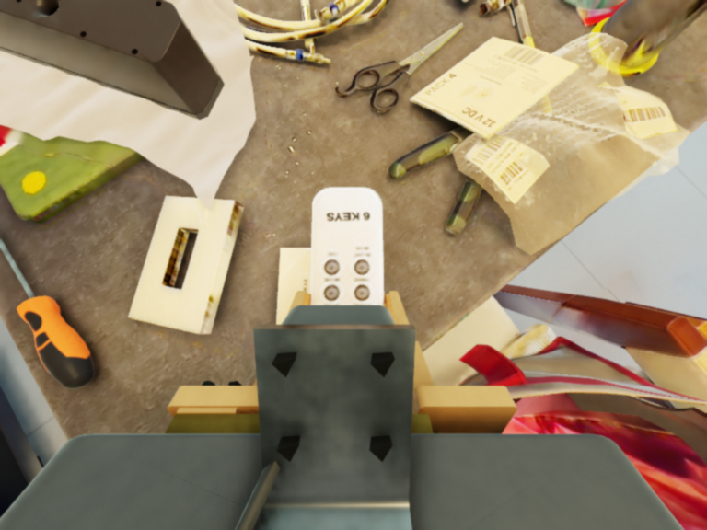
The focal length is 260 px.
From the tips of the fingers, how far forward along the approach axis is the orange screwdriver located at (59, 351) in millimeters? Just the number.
26
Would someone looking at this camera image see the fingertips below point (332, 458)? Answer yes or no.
No
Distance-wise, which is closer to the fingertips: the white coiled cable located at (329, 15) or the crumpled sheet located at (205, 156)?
crumpled sheet
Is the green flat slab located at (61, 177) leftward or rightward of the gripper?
left
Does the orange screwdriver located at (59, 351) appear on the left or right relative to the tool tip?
left
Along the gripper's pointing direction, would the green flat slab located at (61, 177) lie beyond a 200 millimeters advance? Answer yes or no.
No
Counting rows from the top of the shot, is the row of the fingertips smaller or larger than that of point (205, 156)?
Larger
